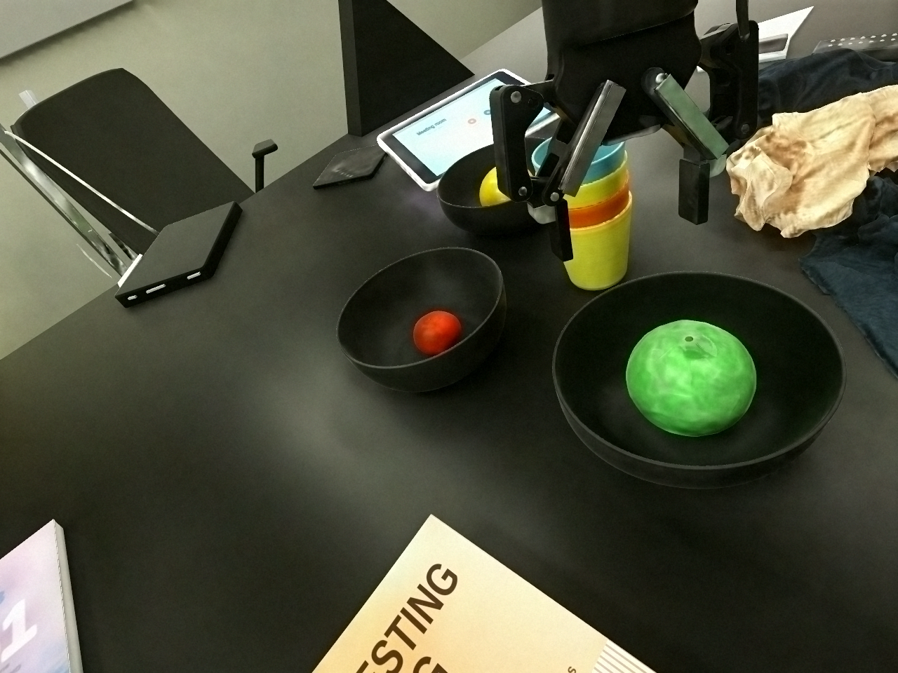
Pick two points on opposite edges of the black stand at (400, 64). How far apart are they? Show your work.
Physical span ≈ 26.0 cm
Endpoints: (343, 69), (458, 60)
Span in pixels = sqrt((458 - 343)^2 + (69 - 60)^2) = 115 px
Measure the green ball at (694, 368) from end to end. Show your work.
Physical span ≈ 7.5 cm
Endpoints: (669, 432), (712, 325)
Span in pixels = sqrt((712 - 669)^2 + (432 - 325)^2) = 115 px
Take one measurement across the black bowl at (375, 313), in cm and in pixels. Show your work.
Physical span ≈ 16.5 cm
Endpoints: (349, 360), (503, 283)
Span in pixels = sqrt((503 - 349)^2 + (360 - 283)^2) = 172 px
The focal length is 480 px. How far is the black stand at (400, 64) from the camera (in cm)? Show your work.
Distance = focal length * physical span / span in pixels = 480 * 26.0 / 115 = 108.5 cm
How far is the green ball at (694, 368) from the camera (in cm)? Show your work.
Distance = focal length * physical span / span in pixels = 480 * 7.5 / 115 = 31.3 cm
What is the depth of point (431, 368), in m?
0.401
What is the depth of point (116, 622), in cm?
39.4
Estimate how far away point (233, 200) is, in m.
1.528
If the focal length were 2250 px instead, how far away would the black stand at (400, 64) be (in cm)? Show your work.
Distance = focal length * physical span / span in pixels = 2250 * 26.0 / 115 = 508.7 cm
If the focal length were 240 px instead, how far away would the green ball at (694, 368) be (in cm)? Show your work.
Distance = focal length * physical span / span in pixels = 240 * 7.5 / 115 = 15.7 cm
